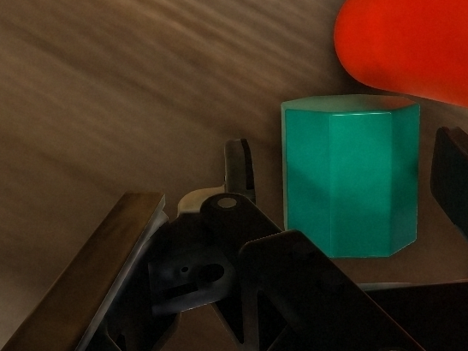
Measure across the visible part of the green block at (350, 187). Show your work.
Actual size ≈ 4.9 cm
Edge pixels: (350, 94), (350, 257)
Apparent size = 257 − 94 = 163 px
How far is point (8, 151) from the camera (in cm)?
18.4
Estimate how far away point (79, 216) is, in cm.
18.9
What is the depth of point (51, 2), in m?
0.175
